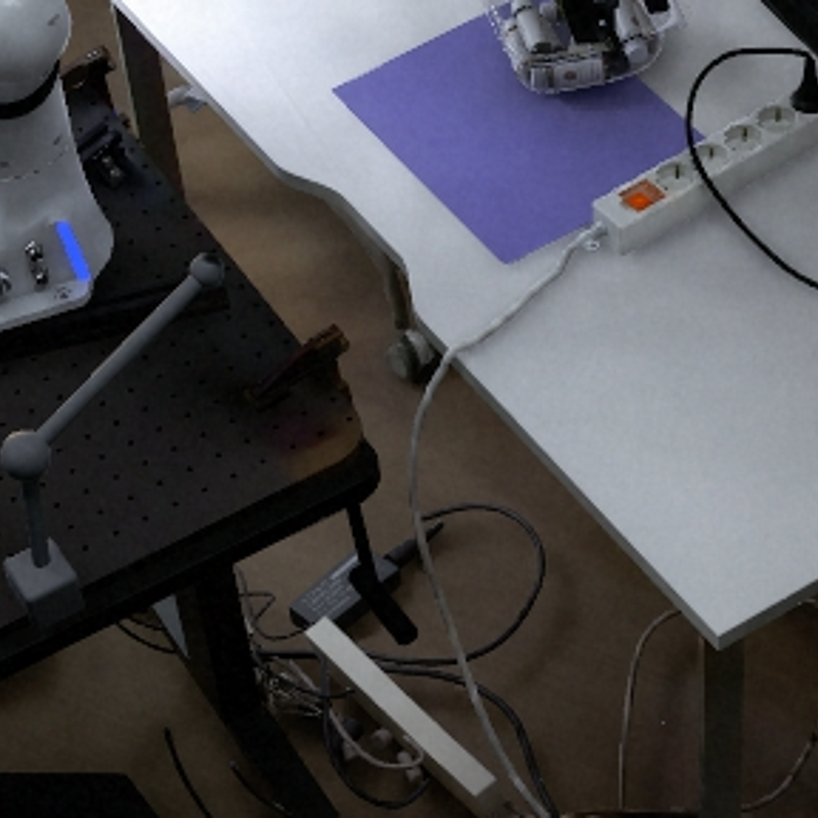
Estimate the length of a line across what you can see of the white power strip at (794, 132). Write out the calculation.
Actual size ≈ 6.0 cm
Edge pixels: (776, 99), (806, 152)
Apparent size = √((806 - 776)² + (152 - 99)²) = 61 px
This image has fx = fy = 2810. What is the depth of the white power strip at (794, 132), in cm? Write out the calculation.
Depth = focal length × actual size / apparent size = 2810 × 6.0 / 61 = 276.4 cm
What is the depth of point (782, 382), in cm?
258.0
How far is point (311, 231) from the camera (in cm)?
385.2
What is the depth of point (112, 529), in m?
2.50
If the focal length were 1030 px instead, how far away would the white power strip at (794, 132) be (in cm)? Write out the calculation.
Depth = focal length × actual size / apparent size = 1030 × 6.0 / 61 = 101.3 cm
